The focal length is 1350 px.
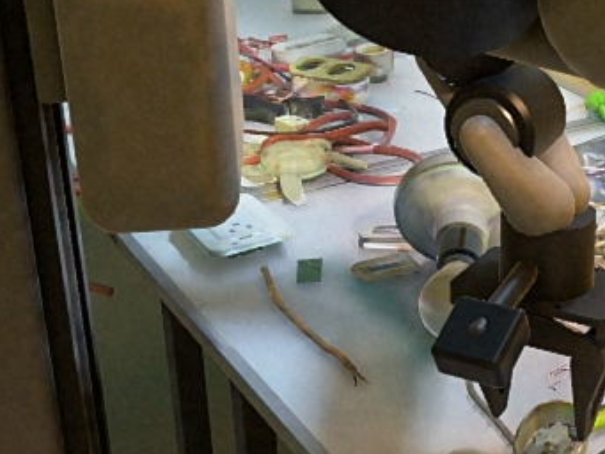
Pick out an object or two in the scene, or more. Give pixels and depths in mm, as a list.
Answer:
- short translucent cylinder (542, 435): 859 mm

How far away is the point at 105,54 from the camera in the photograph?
29.76 inches

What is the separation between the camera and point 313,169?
1.322 meters

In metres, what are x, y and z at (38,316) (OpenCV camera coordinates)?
(-0.164, 0.056, 0.858)

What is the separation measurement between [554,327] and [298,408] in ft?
0.781

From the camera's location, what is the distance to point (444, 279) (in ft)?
3.253

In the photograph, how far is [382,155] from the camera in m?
1.392

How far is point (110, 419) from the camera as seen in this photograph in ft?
7.854

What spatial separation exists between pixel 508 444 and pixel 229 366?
9.05 inches

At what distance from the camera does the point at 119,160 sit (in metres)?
0.781

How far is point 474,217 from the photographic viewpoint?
1076 mm

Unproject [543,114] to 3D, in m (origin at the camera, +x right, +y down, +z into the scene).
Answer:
(0.136, -0.064, 0.754)

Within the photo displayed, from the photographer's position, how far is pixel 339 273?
45.04 inches
